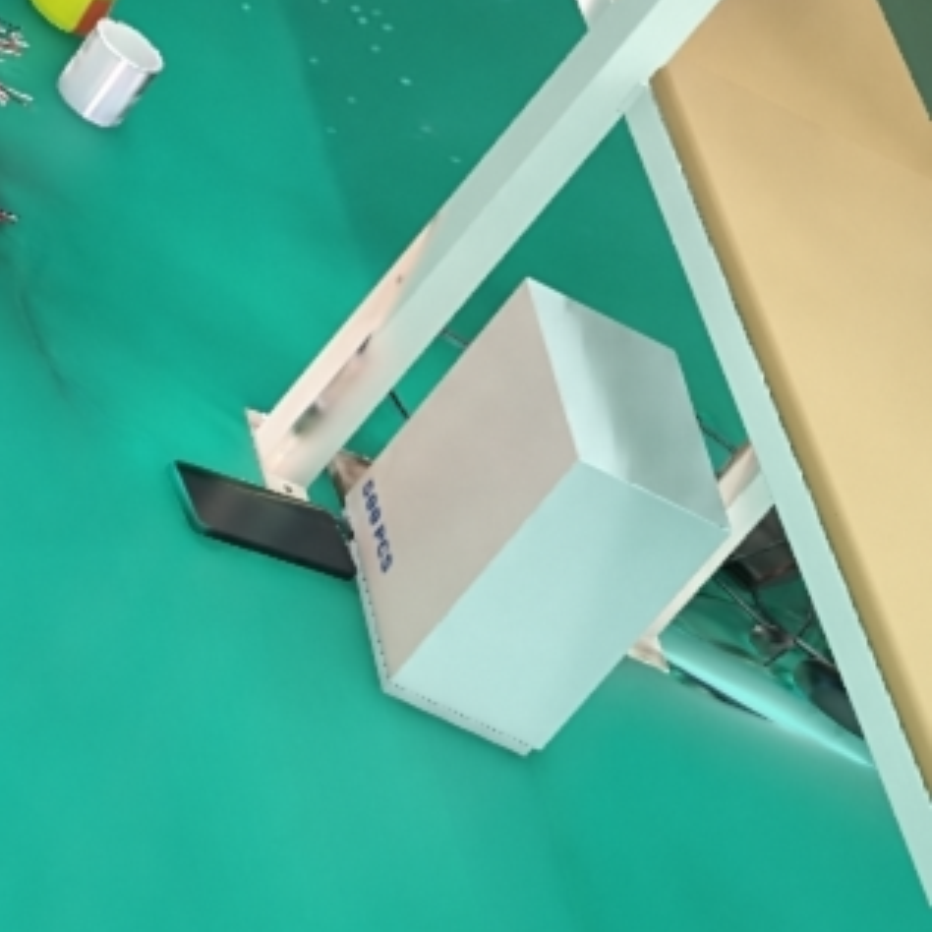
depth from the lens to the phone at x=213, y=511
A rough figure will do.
4.3 meters
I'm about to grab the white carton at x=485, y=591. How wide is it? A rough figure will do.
0.3 meters
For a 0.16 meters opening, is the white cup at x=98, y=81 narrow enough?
yep
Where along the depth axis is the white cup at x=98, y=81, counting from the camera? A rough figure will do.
4.6 meters
